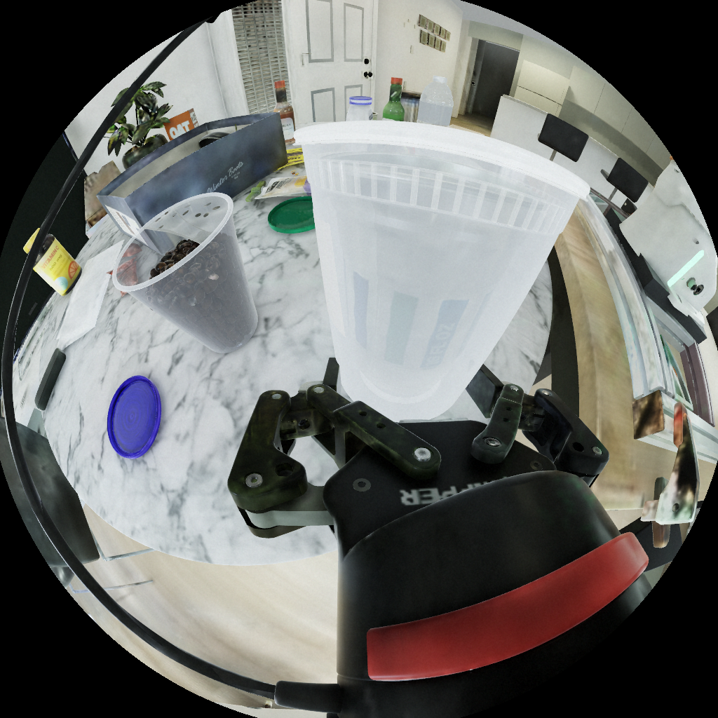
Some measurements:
Along the camera's viewing axis, the blue lid at (135, 401) is 19.2 cm out.
In this image, the depth of the white paper at (85, 316) is roughly 24.3 cm.
The camera sees the plastic cup at (198, 282) at a depth of 13.0 cm.
The distance from the camera to the clear cup at (413, 212) is 5.5 cm.
The Euclidean distance from the plastic cup at (198, 282) to the white paper at (85, 316) measures 36.9 cm.
The distance from the camera to pixel (545, 418) is 11.4 cm.
The range from the camera to the small packet at (278, 188) is 31.3 cm.
